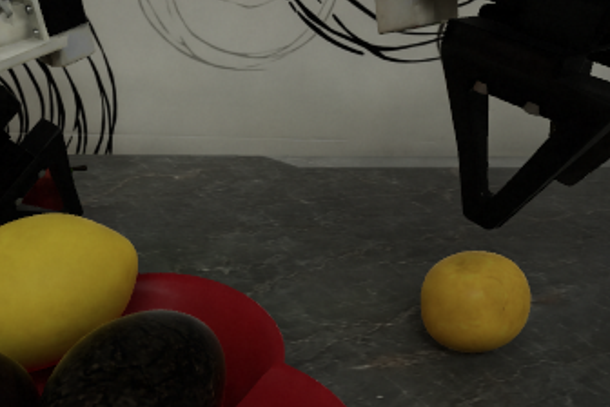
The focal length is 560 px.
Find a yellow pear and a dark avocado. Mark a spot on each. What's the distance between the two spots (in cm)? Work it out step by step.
Yellow pear: at (471, 311), depth ≈ 28.4 cm
Dark avocado: at (149, 389), depth ≈ 17.6 cm
Difference across the image ≈ 14.8 cm
Depth difference = 28.4 − 17.6 = 10.8 cm
Distance = √(difference across the image² + depth difference²) = √(14.8² + 10.8²) = 18.3 cm
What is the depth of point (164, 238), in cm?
40.8
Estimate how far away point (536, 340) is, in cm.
32.3
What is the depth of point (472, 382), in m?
0.288
